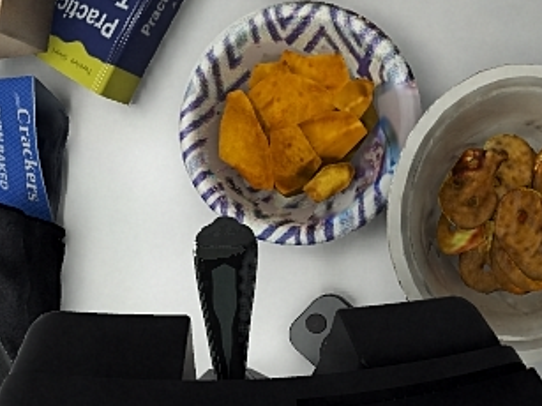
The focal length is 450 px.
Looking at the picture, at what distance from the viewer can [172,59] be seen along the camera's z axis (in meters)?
0.336

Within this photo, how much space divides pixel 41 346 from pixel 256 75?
10.90 inches

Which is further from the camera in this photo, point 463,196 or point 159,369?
point 463,196

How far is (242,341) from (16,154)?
0.301 meters

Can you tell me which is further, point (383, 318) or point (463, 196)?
point (463, 196)

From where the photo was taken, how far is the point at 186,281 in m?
0.330

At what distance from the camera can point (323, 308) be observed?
0.291 metres

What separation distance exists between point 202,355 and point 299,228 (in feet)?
0.437

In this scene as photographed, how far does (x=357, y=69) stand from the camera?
0.924 ft

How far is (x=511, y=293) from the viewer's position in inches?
10.01

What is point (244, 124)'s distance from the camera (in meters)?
0.298

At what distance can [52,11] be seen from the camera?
320mm

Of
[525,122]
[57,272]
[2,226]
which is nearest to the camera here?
[525,122]

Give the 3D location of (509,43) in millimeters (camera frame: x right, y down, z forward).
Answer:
(163, -100, 264)

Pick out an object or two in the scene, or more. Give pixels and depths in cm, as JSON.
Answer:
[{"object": "patterned bowl", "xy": [385, 60], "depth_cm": 25.2}, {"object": "blue snack package", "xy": [20, 165], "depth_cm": 34.7}]

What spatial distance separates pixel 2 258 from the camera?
30.5 centimetres

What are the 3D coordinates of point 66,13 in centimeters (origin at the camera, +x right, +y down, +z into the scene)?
(-16.5, -15.2, 31.8)

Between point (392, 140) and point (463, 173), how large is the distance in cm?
5.0
